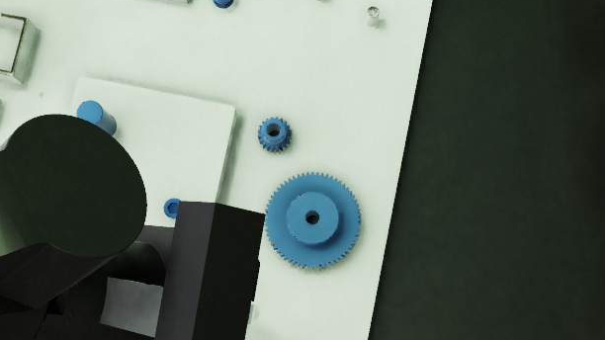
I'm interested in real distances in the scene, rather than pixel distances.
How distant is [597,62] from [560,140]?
5.9cm

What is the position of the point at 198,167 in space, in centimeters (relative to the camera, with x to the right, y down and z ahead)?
(-6.7, -0.2, 57.2)

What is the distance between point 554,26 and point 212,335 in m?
0.373

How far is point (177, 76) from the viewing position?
1.958 feet

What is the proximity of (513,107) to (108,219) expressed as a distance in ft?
1.157

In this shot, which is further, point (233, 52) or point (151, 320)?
point (233, 52)

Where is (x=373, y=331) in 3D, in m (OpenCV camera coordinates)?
(0.046, 0.104, 0.572)

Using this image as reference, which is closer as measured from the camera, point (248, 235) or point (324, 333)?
point (248, 235)

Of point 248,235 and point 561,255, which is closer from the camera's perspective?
point 248,235

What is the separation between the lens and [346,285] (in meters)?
0.571

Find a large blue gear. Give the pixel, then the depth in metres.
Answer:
(330, 227), 0.557 metres

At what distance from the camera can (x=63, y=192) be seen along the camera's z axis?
313 mm

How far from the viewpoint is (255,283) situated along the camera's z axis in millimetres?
413

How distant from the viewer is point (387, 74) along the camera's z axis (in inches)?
23.42

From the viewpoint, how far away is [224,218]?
1.123 ft

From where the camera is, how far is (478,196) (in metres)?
0.586

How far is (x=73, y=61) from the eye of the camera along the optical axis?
599 mm

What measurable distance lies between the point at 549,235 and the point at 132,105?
0.932 feet
